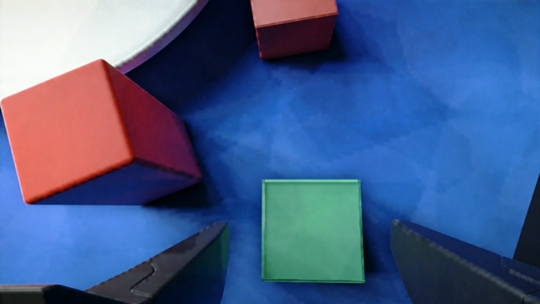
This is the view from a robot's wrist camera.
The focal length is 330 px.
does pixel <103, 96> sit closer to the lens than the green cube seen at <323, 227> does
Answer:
Yes
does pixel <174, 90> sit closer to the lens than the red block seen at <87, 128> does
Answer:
No
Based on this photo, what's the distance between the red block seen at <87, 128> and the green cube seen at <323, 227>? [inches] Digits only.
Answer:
2.8
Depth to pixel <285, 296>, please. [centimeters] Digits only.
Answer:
12.5
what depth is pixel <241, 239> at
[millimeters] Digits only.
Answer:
130
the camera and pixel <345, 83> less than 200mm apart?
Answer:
Yes
